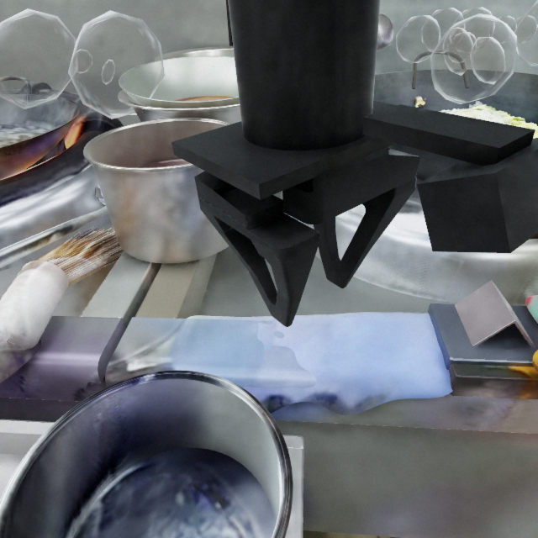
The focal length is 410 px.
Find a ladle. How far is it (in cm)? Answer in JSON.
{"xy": [6, 255], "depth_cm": 51.9}
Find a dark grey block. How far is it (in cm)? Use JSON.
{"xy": [476, 356], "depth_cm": 35.6}
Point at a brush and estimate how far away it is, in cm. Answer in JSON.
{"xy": [33, 316], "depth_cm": 39.6}
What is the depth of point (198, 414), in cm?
31.5
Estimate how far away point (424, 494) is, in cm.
48.3
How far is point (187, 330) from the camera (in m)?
0.425
